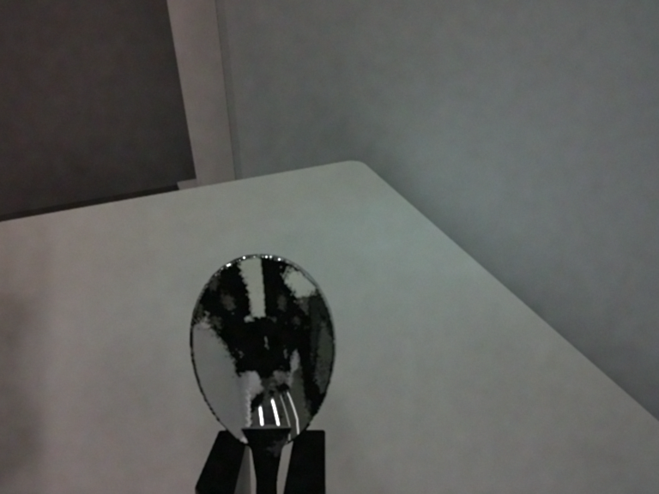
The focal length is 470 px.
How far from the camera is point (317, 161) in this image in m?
0.947

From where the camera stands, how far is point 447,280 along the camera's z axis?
0.481 meters

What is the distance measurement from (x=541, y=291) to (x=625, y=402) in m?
0.125

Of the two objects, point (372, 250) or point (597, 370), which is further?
point (372, 250)

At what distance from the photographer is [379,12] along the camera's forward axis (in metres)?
0.612

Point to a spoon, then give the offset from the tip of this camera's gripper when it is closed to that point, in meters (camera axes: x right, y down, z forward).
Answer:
(283, 351), offset (0.003, -0.027, -0.010)

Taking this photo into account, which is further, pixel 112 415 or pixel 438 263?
pixel 438 263

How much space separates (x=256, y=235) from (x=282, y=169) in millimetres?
676

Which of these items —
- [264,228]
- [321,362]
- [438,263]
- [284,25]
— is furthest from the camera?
[284,25]

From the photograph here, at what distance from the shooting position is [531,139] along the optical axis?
42.5 cm

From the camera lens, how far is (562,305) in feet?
1.428

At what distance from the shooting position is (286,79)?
1.015 metres

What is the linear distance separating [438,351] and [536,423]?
9.1 cm

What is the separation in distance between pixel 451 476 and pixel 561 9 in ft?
1.177

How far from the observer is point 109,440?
1.082 feet

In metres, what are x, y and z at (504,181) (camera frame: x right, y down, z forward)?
(0.175, -0.066, 0.469)

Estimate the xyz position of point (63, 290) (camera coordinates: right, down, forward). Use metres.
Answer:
(-0.262, 0.043, 0.461)

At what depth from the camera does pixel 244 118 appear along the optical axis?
1468 mm
